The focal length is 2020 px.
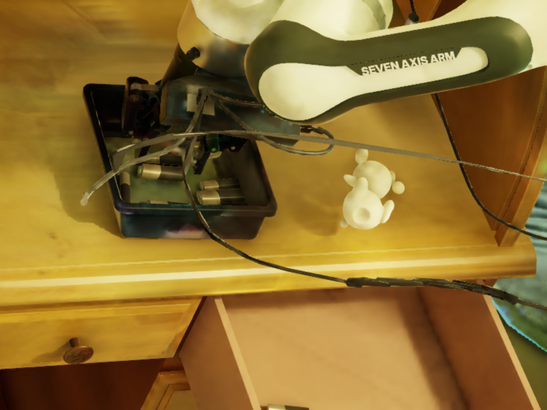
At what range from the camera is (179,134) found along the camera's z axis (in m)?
1.559

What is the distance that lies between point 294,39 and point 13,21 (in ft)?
1.646

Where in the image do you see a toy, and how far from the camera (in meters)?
[362,207], 2.062 meters

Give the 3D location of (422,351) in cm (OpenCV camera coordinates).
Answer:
(16.8, 16.6, 228.2)

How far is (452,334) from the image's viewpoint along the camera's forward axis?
227.2 cm

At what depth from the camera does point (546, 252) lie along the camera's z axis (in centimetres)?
312.6

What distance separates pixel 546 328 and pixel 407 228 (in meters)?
1.018

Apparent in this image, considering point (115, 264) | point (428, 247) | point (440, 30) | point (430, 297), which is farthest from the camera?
point (430, 297)

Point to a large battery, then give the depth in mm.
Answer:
[157, 175], 2072 mm

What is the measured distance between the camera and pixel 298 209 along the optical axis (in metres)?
2.126

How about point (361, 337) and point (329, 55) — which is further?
point (361, 337)

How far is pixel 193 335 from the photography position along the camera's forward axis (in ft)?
7.003

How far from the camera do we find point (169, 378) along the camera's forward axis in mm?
2186

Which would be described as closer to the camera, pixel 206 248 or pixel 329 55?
pixel 329 55

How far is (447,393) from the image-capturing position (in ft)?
7.397

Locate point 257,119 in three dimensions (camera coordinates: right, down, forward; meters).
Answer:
(-0.015, -0.080, 1.896)

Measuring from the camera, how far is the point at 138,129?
2.015 meters

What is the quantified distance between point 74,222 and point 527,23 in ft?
1.772

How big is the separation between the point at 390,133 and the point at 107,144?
0.342 metres
